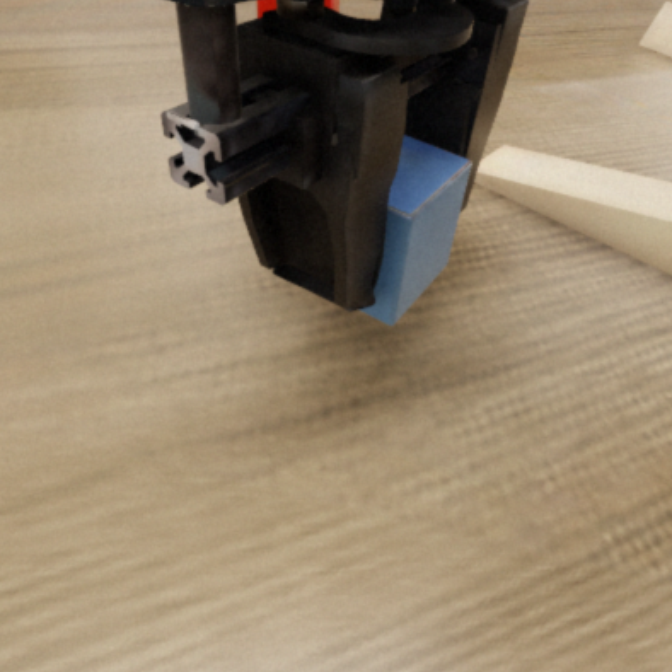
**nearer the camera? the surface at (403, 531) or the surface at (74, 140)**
The surface at (403, 531).

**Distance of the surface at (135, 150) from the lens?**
20 cm.

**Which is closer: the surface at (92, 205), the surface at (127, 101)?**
The surface at (92, 205).

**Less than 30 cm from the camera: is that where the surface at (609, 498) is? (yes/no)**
Yes.

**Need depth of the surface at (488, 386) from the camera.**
14 cm.

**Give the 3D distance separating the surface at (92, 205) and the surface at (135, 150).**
4 cm.

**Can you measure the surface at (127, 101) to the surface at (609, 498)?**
22 cm.

